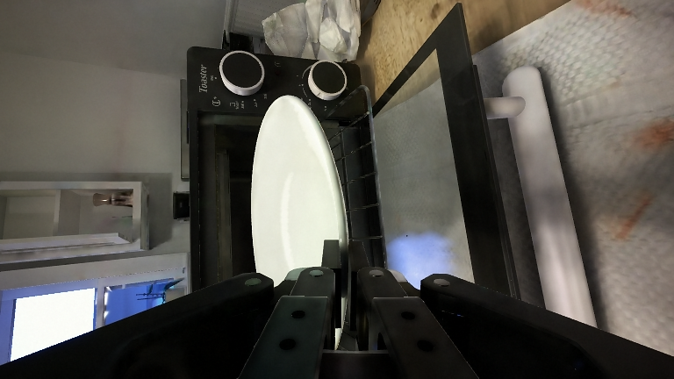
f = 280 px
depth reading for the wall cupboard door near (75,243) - 53.2 inches
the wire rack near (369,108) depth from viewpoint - 8.6 inches
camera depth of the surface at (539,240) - 6.2 inches
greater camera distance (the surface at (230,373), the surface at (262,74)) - The surface at (262,74)
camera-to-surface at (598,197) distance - 6.1 inches
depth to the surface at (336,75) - 12.1 inches
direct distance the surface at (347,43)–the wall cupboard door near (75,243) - 65.6 inches
